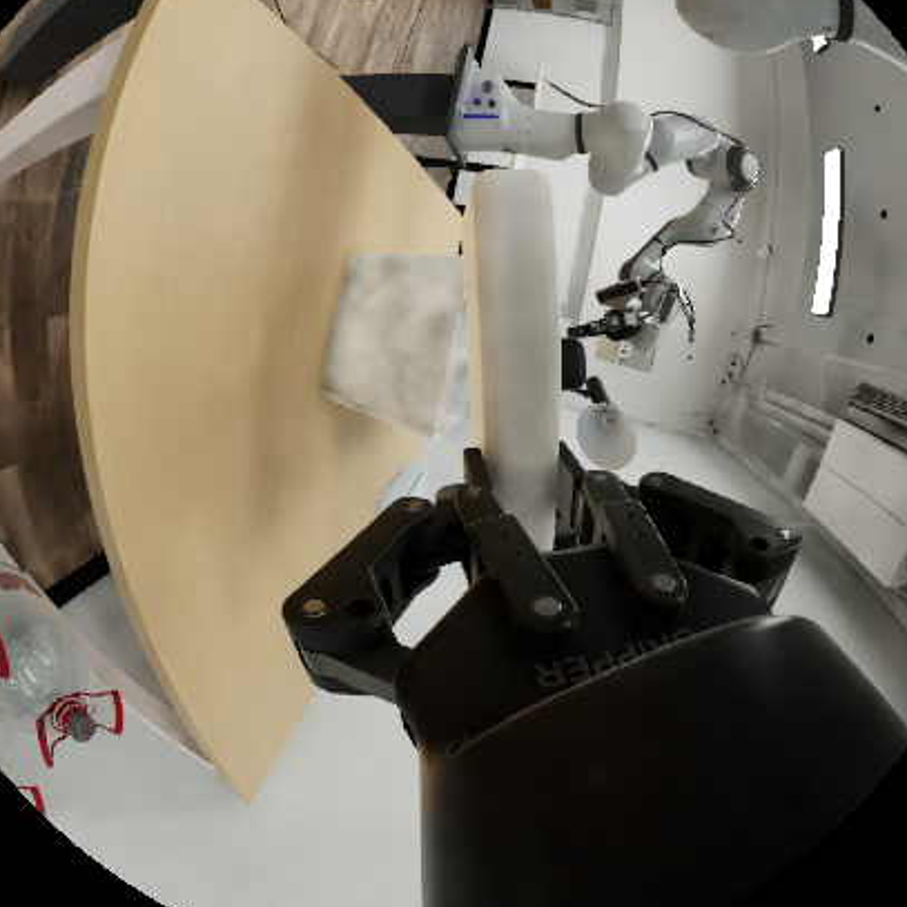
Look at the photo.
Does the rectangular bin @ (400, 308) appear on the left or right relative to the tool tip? Left.
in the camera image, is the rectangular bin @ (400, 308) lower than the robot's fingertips Nope.
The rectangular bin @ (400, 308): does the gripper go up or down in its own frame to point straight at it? Up.
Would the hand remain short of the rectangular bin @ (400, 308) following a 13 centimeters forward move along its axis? Yep.
